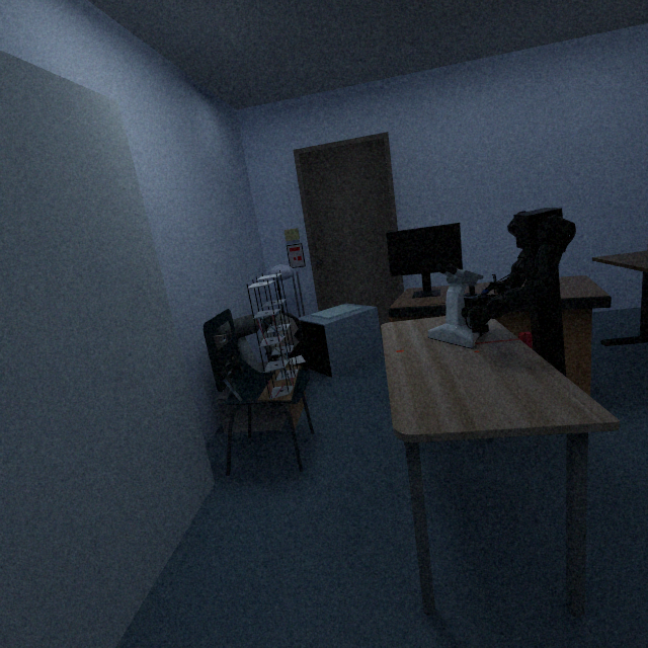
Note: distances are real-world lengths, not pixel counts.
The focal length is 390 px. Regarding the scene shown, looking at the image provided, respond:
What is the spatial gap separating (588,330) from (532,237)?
108.1 centimetres

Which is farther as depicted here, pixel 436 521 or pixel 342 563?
pixel 436 521

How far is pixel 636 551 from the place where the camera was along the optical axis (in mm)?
1443

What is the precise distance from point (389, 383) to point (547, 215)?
2.796 feet

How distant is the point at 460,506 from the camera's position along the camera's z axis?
70.18 inches

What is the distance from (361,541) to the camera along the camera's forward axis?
1677mm

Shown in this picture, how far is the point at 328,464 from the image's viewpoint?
7.370 ft

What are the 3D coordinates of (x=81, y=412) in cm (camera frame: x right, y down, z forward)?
(-83.6, 30.5, 135.3)

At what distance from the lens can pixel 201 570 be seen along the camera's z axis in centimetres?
165.5

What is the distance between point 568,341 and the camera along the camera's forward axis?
2.266m

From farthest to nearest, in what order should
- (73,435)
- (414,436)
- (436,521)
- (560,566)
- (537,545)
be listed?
1. (436,521)
2. (537,545)
3. (560,566)
4. (73,435)
5. (414,436)

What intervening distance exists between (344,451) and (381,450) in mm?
217

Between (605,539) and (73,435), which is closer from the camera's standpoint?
(73,435)

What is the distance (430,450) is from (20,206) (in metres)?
2.141

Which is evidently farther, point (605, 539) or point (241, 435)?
point (241, 435)

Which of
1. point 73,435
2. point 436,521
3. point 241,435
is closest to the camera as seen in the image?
point 73,435

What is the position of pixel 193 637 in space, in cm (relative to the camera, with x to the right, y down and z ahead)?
(-45.7, 110.1, 137.9)

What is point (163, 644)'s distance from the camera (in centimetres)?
137.1

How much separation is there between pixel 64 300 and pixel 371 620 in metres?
1.513

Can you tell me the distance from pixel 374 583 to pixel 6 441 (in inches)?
51.50

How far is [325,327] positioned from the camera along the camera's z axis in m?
3.328

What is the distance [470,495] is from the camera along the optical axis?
1.840 metres

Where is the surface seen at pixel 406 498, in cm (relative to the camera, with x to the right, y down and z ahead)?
(39.6, 83.8, 188.4)
